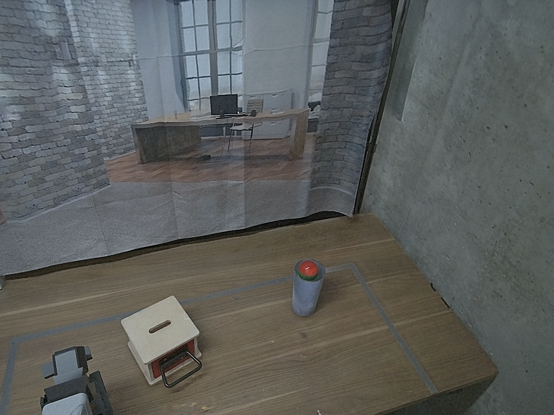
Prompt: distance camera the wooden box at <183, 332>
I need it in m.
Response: 1.044 m

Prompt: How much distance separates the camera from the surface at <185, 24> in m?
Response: 0.978 m

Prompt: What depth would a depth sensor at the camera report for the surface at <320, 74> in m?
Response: 1.185 m

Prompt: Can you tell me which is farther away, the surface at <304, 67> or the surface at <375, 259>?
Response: The surface at <375, 259>

